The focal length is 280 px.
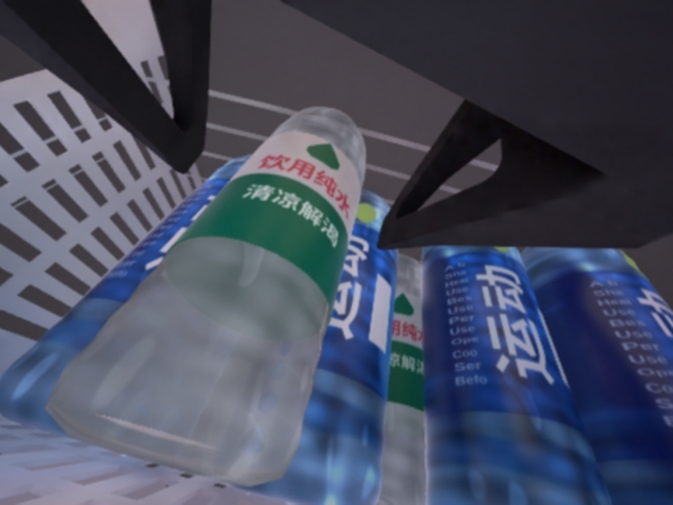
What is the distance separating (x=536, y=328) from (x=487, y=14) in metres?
0.15

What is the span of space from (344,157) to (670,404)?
0.568 feet

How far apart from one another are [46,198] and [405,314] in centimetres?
20.4

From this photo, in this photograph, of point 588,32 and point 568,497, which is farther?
point 568,497

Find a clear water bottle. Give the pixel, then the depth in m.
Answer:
[250,366], 0.063 m

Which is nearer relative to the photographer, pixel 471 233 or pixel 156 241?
pixel 471 233

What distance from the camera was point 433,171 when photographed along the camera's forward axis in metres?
0.09

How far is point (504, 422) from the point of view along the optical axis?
0.11 meters

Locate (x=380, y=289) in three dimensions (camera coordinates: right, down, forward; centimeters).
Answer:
(2.4, 2.0, 15.0)

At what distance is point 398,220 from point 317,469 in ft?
0.28

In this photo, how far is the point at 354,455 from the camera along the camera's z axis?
0.10 meters

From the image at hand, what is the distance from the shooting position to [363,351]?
123 millimetres

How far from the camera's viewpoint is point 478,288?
0.15 metres

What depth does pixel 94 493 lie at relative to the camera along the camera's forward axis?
0.07m

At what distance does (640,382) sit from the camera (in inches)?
4.74

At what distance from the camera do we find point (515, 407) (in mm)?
111

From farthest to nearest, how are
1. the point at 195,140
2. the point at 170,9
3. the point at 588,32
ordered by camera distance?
the point at 195,140 → the point at 170,9 → the point at 588,32

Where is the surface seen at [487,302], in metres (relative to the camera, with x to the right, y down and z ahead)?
(0.081, 0.027, 0.147)
